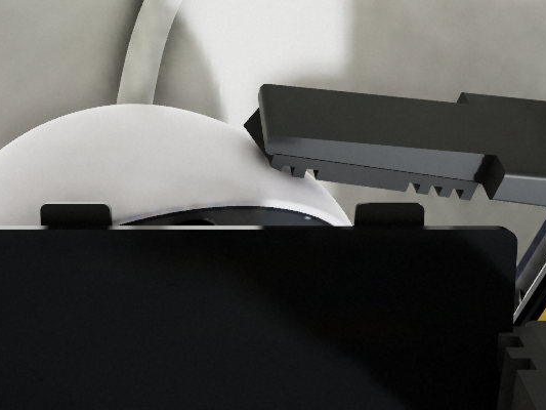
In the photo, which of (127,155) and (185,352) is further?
(127,155)

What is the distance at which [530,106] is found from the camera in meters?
0.141

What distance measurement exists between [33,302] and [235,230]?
23 mm

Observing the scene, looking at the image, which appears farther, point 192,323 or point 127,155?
point 127,155

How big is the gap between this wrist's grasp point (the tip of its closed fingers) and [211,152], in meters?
0.043

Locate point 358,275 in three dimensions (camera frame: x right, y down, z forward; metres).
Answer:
(0.009, 0.007, 0.081)

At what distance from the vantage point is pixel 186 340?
82mm

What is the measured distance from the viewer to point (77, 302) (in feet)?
0.266

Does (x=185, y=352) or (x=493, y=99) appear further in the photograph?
(x=493, y=99)

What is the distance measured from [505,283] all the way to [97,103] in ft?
0.381

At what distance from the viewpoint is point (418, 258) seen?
0.264ft

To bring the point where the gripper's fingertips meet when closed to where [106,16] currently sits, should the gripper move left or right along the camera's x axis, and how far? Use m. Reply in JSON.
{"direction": "left", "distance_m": 0.032}

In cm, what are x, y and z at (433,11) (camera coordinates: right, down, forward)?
(4.6, -5.5, 21.7)

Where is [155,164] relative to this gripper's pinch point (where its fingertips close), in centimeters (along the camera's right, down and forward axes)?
(-1.3, -2.6, 2.6)

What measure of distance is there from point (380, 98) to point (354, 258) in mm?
60

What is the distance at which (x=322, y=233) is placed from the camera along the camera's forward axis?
0.080m

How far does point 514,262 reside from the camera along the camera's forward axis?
0.081m

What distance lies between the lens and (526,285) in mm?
177

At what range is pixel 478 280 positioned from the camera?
0.081 m

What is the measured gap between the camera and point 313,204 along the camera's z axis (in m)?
0.124

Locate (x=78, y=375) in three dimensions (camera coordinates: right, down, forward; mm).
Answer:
(-21, 18, 82)

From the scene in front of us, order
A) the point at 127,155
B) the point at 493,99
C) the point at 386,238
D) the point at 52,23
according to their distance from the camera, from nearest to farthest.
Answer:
1. the point at 386,238
2. the point at 127,155
3. the point at 493,99
4. the point at 52,23

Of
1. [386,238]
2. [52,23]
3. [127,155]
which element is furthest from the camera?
[52,23]

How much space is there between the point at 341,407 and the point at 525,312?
0.106 metres

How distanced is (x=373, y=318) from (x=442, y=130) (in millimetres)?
56
